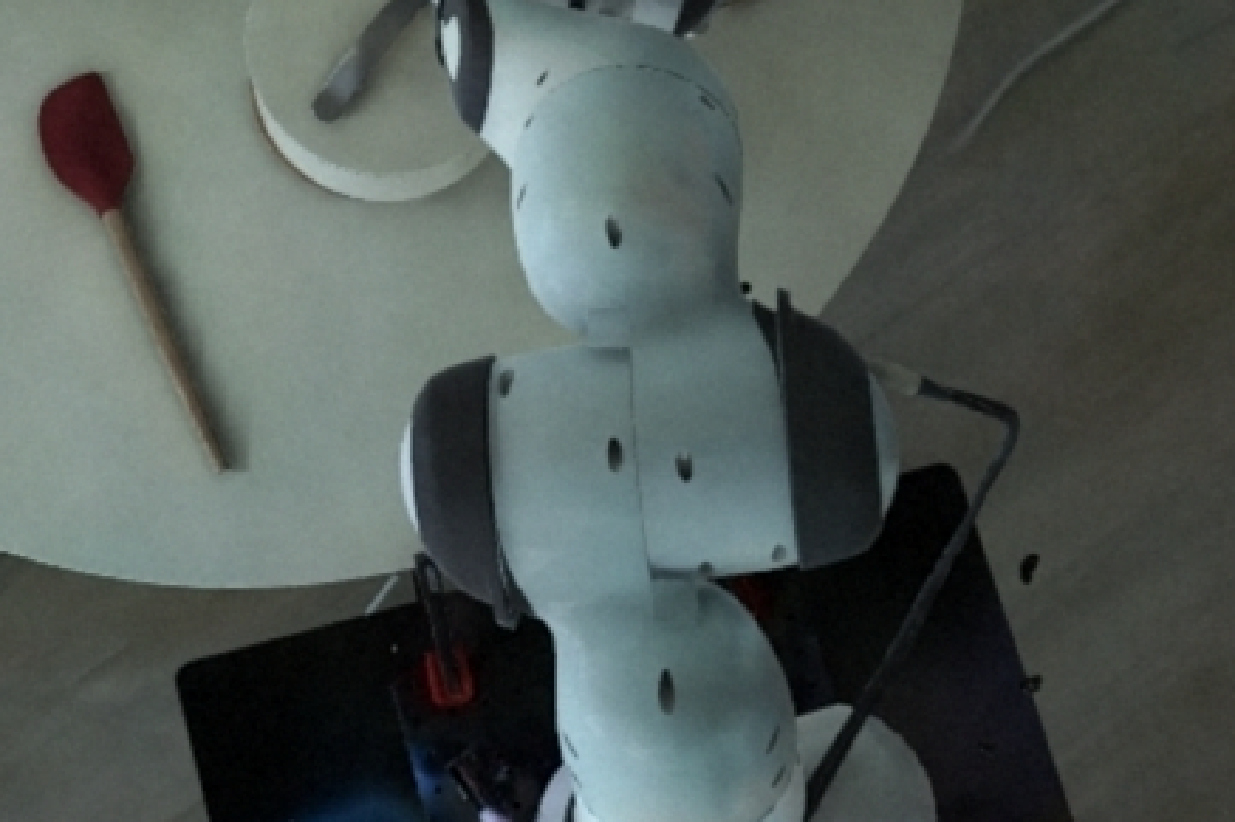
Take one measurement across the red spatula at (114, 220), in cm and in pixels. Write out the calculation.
Actual size ≈ 31.8 cm
Opposite edges: (60, 84), (215, 471)
Size in the image = √((215 − 60)² + (471 − 84)²) = 417 px
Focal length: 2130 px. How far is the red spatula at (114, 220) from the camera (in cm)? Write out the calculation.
Distance = focal length × actual size ÷ size in the image = 2130 × 31.8 ÷ 417 = 162.4 cm
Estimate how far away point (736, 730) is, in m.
0.915
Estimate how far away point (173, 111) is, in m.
1.632
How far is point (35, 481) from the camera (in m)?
1.572
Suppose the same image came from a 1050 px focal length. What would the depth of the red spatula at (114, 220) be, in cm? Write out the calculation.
Distance = focal length × actual size ÷ size in the image = 1050 × 31.8 ÷ 417 = 80.1 cm
